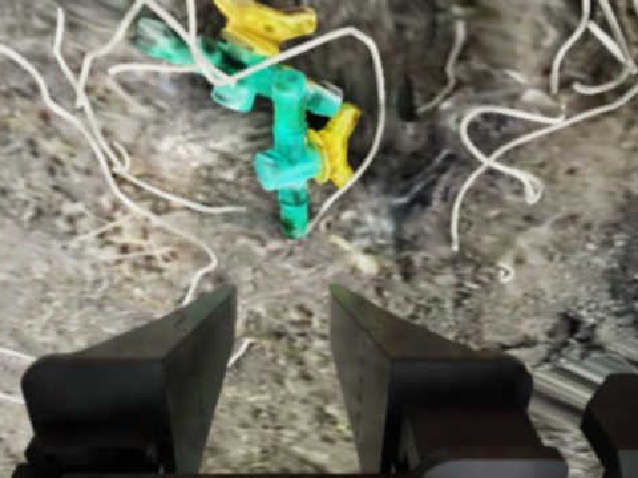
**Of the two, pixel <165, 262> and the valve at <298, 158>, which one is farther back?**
Pixel <165, 262>.

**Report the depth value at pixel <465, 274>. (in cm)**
34.6 cm.

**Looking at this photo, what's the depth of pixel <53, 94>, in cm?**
27.8 cm.

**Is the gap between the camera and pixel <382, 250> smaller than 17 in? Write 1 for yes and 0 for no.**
1

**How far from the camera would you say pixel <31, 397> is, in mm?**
111 mm.

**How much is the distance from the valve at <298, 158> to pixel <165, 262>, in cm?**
11.8 cm.

